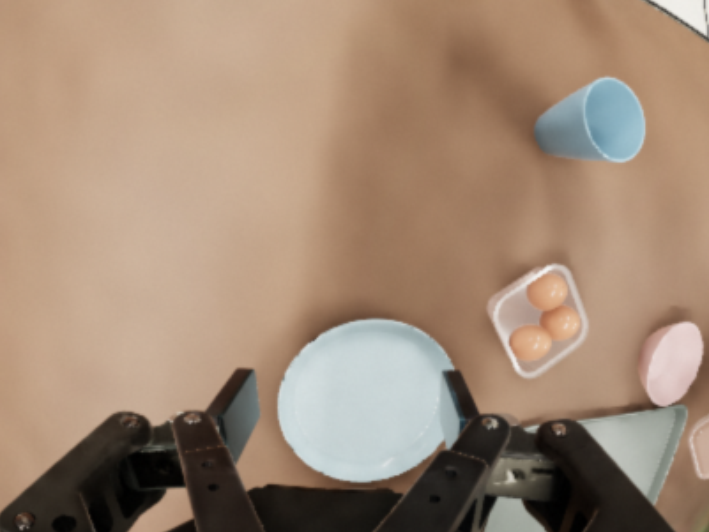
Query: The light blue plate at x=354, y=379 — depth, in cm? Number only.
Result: 43
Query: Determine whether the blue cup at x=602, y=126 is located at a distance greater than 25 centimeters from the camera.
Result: yes
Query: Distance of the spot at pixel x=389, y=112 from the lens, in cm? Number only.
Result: 41
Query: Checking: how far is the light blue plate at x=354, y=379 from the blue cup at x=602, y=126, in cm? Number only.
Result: 37
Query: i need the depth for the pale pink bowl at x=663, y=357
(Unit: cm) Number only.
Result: 50
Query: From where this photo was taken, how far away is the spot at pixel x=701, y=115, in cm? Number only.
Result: 47
